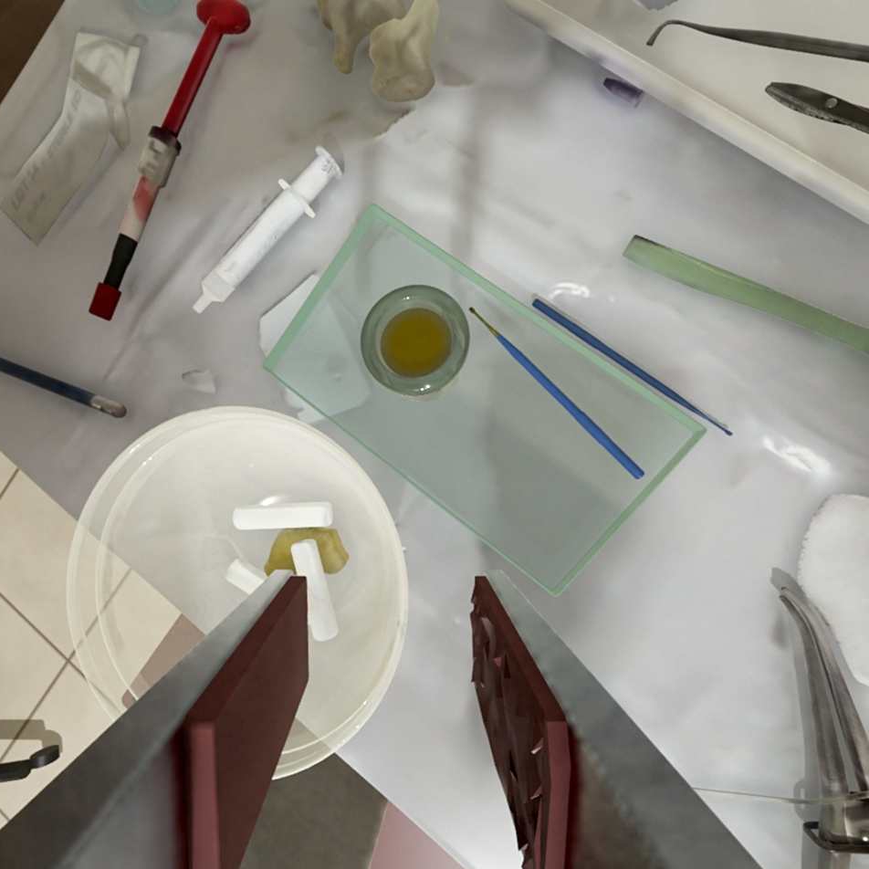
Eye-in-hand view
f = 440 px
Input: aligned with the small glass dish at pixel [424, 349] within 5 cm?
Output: No.
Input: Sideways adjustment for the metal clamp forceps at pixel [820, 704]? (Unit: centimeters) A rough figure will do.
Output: Right 14 cm.
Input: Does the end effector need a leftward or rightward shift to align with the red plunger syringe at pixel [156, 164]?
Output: Left.
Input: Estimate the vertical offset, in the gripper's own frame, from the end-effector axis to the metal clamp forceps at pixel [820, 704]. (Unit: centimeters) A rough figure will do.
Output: Down 5 cm.
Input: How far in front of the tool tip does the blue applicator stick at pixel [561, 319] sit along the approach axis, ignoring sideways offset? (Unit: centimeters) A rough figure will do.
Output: 9 cm.
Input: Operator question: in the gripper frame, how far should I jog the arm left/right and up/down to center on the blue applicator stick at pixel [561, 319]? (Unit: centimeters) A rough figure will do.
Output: Right 6 cm, up 8 cm.
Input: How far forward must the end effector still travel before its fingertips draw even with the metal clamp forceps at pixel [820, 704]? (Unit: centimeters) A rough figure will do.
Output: 6 cm.
